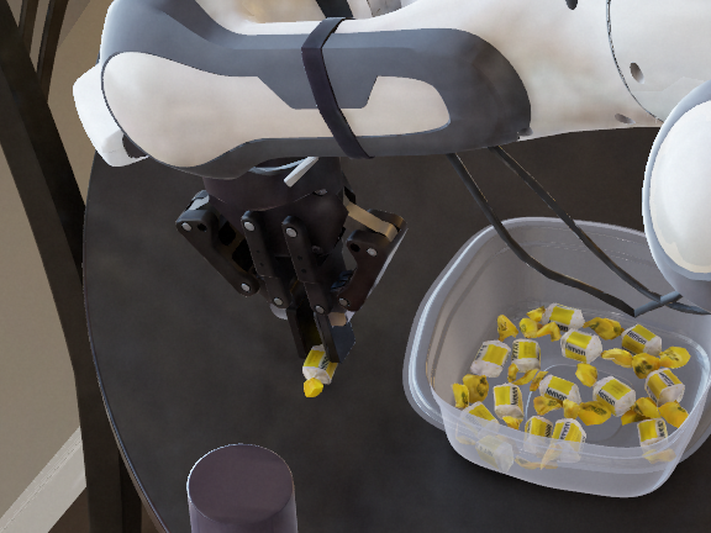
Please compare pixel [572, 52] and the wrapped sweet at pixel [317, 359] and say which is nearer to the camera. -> pixel [572, 52]
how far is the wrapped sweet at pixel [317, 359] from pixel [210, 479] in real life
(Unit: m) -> 1.09 m
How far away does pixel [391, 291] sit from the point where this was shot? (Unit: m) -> 2.12 m
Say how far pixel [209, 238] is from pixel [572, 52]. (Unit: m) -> 0.44 m
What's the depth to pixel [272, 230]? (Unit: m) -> 1.98 m
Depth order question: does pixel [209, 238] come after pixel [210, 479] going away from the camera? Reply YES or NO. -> YES
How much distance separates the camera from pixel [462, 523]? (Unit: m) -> 1.99 m
